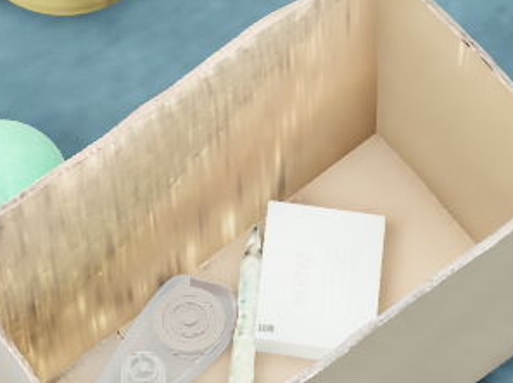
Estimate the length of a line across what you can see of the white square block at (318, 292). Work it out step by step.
Actual span: about 7.1 cm
Endpoints: (311, 358), (328, 208)
Span in the image = sqrt((328 - 311)^2 + (358 - 208)^2) = 151 px
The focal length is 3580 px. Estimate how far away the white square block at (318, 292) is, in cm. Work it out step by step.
Depth = focal length * actual span / span in the image = 3580 * 7.1 / 151 = 168.3 cm
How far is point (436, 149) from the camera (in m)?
1.594
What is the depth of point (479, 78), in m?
1.504
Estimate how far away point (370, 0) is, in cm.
154.5
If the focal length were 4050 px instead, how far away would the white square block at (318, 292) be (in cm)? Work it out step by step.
Depth = focal length * actual span / span in the image = 4050 * 7.1 / 151 = 190.4 cm
